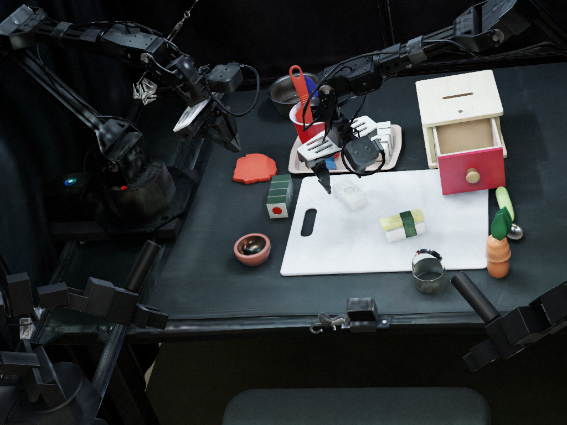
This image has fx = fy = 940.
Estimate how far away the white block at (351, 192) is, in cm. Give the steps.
Physical size ≈ 4.1 cm
Edges: (342, 202), (357, 187)
Size in pixels = √((357 − 342)² + (202 − 187)²) = 21 px
Distance = focal length × physical size ÷ size in pixels = 940 × 4.1 ÷ 21 = 183.5 cm
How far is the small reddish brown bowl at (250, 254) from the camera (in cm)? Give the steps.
Physical size ≈ 6.6 cm
Edges: (235, 255), (270, 244)
Size in pixels = √((270 − 235)² + (255 − 244)²) = 37 px
Distance = focal length × physical size ÷ size in pixels = 940 × 6.6 ÷ 37 = 167.7 cm
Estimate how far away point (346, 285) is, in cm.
161.8
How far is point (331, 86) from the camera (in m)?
1.594
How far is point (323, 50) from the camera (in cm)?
209.7
